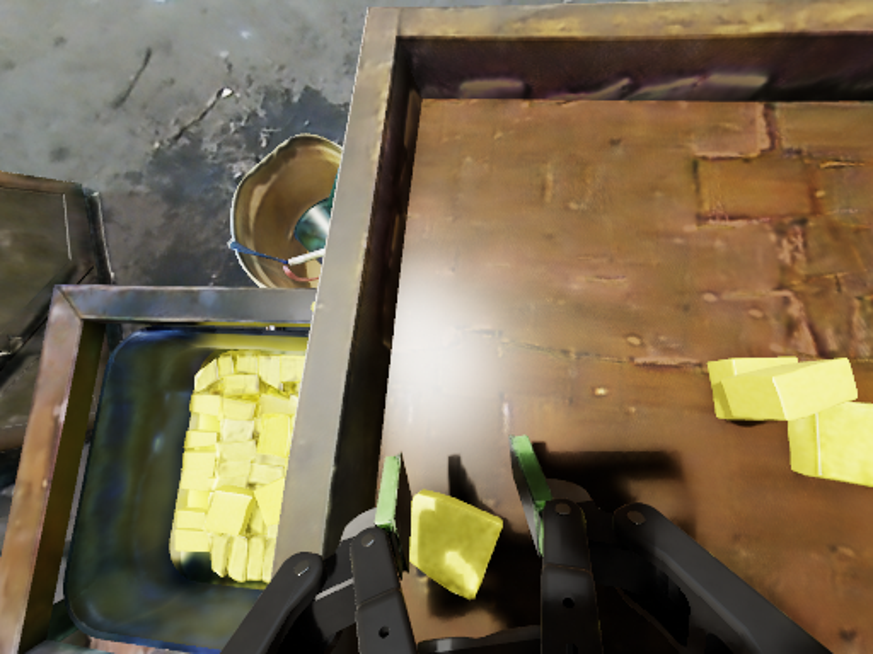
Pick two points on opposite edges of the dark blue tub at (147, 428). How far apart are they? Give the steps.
Real span ≈ 30.4 cm
Edges: (122, 643), (181, 286)
Span in pixels = √((181 − 122)² + (643 − 286)²) = 362 px
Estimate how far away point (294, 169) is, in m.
0.634
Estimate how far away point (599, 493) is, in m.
0.212
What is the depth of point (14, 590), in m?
0.276
